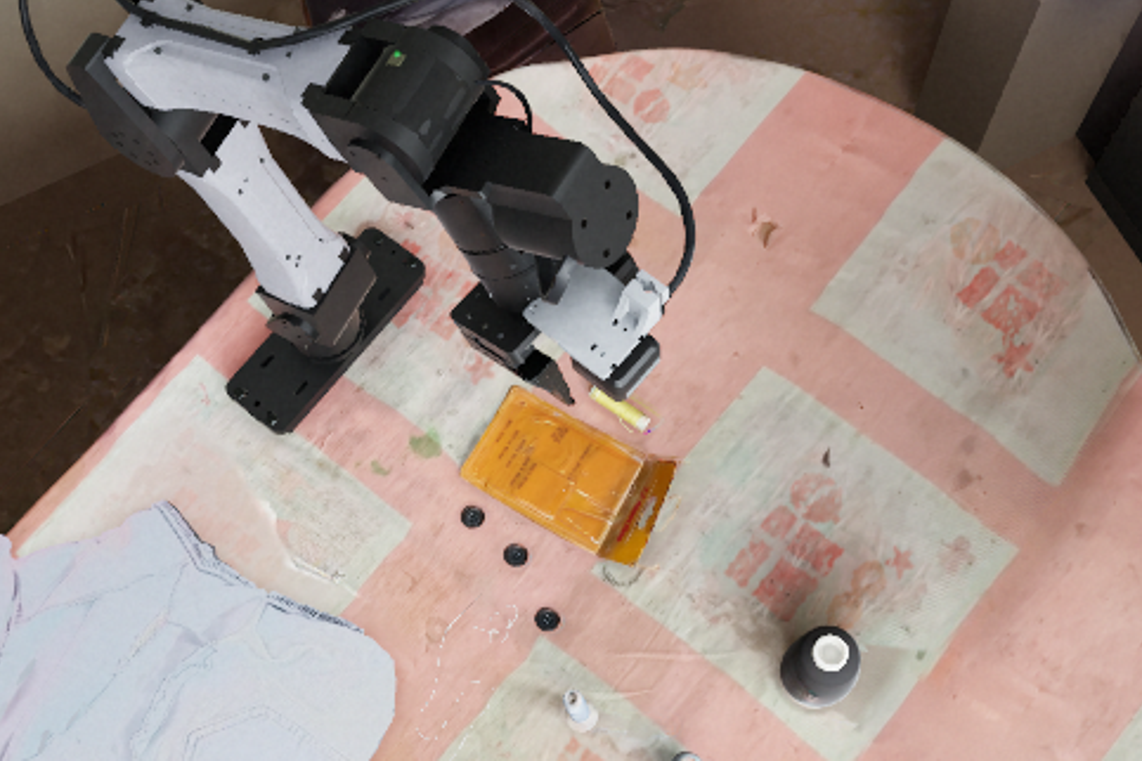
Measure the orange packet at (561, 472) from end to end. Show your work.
Real span ≈ 16.4 cm
Edge pixels: (484, 434), (657, 519)
Span in the image = √((657 - 484)² + (519 - 434)²) = 193 px
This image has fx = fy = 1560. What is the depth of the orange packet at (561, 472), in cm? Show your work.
Depth = focal length × real span / span in the image = 1560 × 16.4 / 193 = 132.6 cm
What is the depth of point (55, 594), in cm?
131.8
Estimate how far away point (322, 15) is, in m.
1.791
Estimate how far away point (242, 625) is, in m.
1.287
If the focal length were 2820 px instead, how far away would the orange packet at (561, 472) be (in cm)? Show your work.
Depth = focal length × real span / span in the image = 2820 × 16.4 / 193 = 239.6 cm
